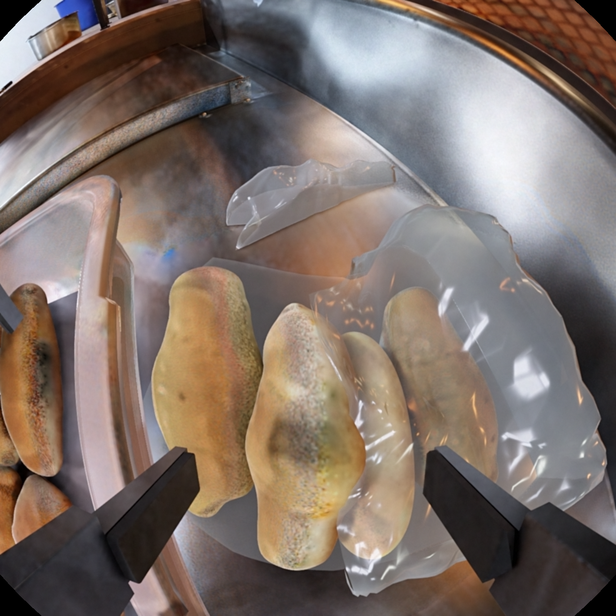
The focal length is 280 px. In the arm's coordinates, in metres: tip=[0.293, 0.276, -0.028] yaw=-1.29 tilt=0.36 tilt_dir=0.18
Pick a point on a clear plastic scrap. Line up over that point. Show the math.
Clear plastic scrap: at (255, 208)
Where the gripper would land: (308, 468)
Gap right in the picture ≈ -0.036 m
Gap up in the picture ≈ 0.162 m
Picture right, in the arm's axes = (cos(yaw), sin(yaw)) = (cos(-1.29), sin(-1.29)) = (0.277, -0.961)
Picture up, in the arm's axes = (-sin(yaw), cos(yaw)) = (0.961, 0.277)
Move = gap right * picture right + gap up * picture up = -0.036 * (0.277, -0.961) + 0.162 * (0.961, 0.277) = (0.146, 0.079) m
New position = tip + move = (0.293, 0.276) + (0.146, 0.079) = (0.439, 0.355) m
Length of the move = sqrt(0.146^2 + 0.079^2) = 0.166 m
Already lined up (within 0.02 m)? 0.166 >= 0.02, so no
